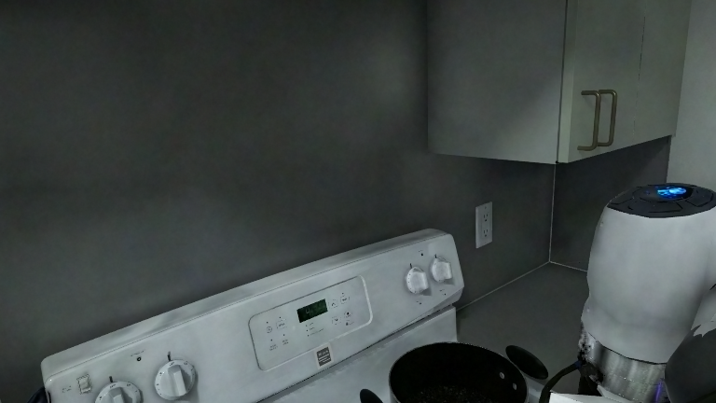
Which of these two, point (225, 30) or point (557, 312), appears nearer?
point (225, 30)

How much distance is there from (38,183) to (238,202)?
27.3 cm

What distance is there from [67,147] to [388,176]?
0.575 meters

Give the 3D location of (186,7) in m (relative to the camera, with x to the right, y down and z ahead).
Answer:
(-0.249, -0.281, 0.655)

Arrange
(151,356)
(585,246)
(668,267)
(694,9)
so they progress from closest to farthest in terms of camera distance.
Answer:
(668,267) < (151,356) < (694,9) < (585,246)

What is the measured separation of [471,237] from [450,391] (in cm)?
44.3

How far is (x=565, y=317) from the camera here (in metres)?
1.138

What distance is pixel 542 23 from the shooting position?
2.548ft

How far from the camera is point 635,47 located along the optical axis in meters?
0.907

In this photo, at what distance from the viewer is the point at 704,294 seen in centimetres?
33.5

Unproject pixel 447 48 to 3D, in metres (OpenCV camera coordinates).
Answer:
(0.185, -0.318, 0.934)

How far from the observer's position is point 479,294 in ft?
4.103

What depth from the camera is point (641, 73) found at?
0.951 meters

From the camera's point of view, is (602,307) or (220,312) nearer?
(602,307)

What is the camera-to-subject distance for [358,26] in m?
0.847

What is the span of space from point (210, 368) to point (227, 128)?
367 mm

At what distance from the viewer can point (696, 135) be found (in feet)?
3.722
